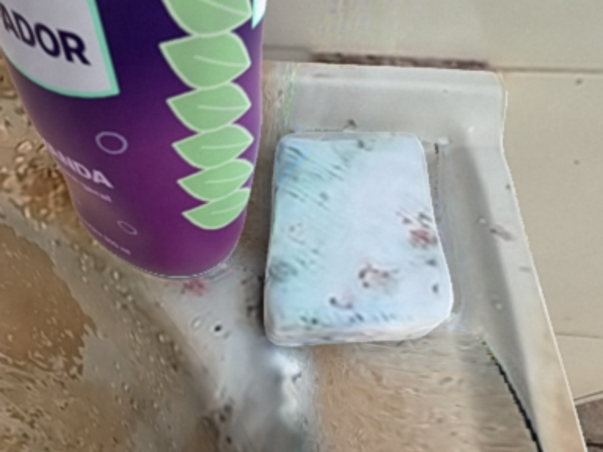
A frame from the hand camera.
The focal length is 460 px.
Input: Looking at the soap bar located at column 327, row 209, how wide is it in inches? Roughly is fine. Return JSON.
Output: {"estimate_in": 2}
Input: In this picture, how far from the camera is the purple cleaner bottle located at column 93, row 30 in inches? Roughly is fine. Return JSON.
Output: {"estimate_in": 3}
